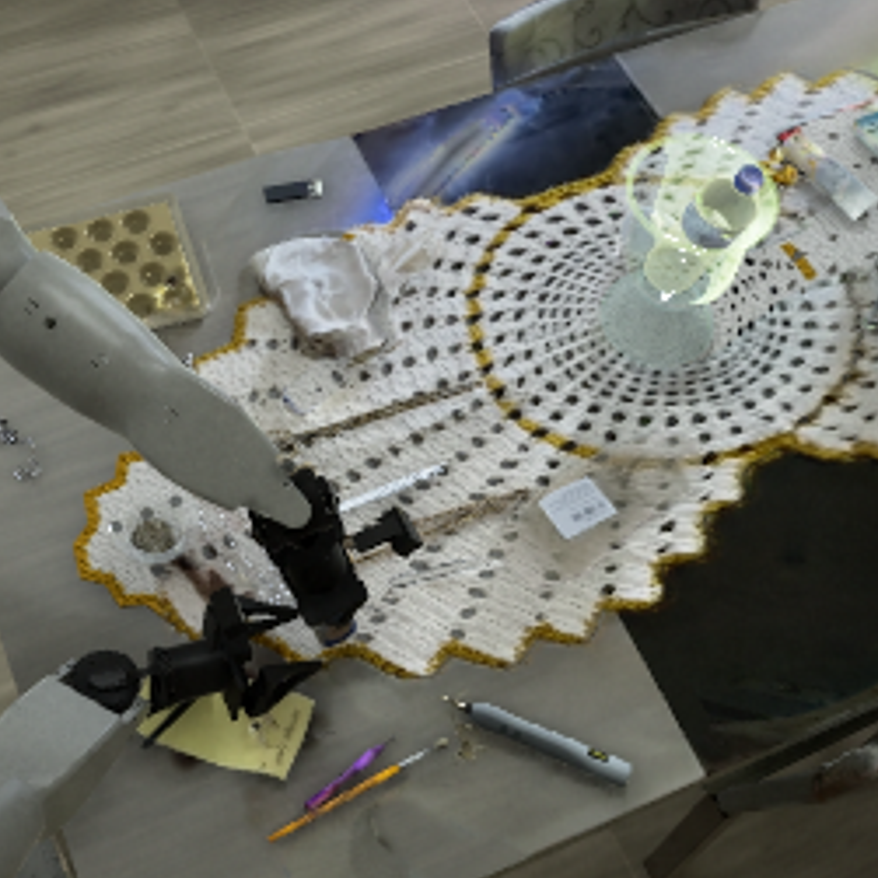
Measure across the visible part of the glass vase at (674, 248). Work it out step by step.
Actual size ≈ 28.5 cm
Edges: (622, 354), (728, 143)
Size in pixels = √((728 - 622)² + (354 - 143)²) = 236 px
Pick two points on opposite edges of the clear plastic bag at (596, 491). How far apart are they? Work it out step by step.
Actual size ≈ 10.1 cm
Edges: (577, 465), (629, 535)
Size in pixels = √((629 - 577)² + (535 - 465)²) = 87 px
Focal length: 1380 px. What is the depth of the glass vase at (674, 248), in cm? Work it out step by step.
Distance from the camera = focal length · actual size / size in pixels = 1380 · 28.5 / 236 = 166.7 cm
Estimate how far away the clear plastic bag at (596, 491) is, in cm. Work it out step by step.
Distance from the camera = focal length · actual size / size in pixels = 1380 · 10.1 / 87 = 160.2 cm
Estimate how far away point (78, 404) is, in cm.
121.0
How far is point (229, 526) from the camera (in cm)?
157.1
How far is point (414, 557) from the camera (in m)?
1.558
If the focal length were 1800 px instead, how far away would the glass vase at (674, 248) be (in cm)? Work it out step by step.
Distance from the camera = focal length · actual size / size in pixels = 1800 · 28.5 / 236 = 217.4 cm
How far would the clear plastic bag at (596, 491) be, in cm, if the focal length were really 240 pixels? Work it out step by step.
Distance from the camera = focal length · actual size / size in pixels = 240 · 10.1 / 87 = 27.9 cm
